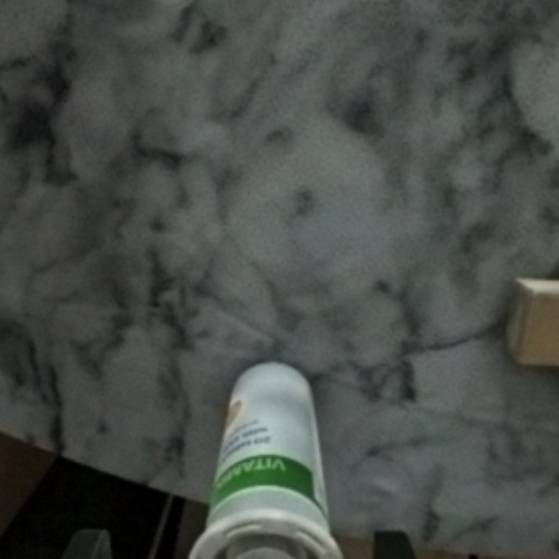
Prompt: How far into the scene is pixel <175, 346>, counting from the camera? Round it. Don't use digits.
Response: Nineteen centimetres.

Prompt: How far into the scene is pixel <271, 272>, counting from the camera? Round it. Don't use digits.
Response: Nineteen centimetres.

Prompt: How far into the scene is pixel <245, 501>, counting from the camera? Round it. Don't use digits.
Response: Twelve centimetres.

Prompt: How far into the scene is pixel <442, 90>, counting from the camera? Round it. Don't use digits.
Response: Seventeen centimetres.

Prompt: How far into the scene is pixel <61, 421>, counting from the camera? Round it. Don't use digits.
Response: Twenty centimetres.

